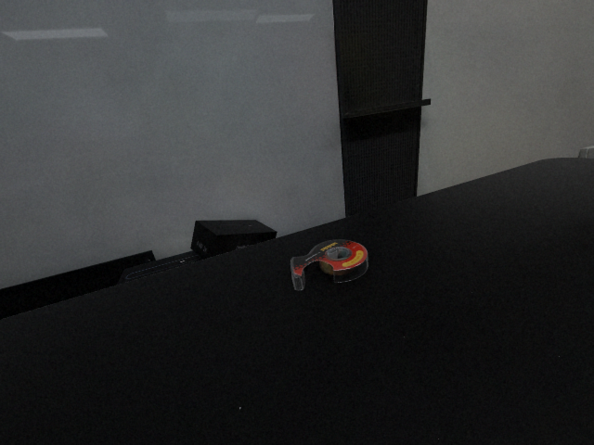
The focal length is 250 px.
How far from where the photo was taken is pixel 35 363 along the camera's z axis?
0.212 metres

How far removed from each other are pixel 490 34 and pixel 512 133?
410 mm

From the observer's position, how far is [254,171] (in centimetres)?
74.3

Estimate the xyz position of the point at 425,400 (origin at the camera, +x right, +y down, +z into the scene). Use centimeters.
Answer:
(7.5, 10.4, 14.7)

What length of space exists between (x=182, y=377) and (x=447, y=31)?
3.653 ft

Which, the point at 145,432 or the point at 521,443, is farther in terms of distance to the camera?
the point at 145,432

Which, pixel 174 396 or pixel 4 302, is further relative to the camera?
pixel 4 302

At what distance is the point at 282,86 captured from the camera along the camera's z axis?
27.28 inches

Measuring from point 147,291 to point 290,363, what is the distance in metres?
0.202

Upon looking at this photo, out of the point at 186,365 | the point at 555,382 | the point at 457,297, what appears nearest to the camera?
the point at 555,382

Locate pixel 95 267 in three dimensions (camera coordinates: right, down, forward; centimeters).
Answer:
(-52.9, 11.8, 65.5)

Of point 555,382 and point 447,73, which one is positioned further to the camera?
point 447,73

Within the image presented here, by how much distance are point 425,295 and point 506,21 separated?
1.165 metres

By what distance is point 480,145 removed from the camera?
1.012m

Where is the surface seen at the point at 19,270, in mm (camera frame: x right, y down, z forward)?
(-696, 120, 628)

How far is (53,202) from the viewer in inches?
23.84

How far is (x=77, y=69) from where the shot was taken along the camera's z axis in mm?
543

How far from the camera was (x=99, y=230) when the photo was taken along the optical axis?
658mm

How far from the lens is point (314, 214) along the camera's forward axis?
2.819 feet

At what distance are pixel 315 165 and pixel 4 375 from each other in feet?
2.411

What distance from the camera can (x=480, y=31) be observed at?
84.4 centimetres

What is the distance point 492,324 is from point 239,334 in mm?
197

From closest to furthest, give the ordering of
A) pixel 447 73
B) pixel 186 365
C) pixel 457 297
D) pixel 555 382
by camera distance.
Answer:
pixel 555 382, pixel 186 365, pixel 457 297, pixel 447 73
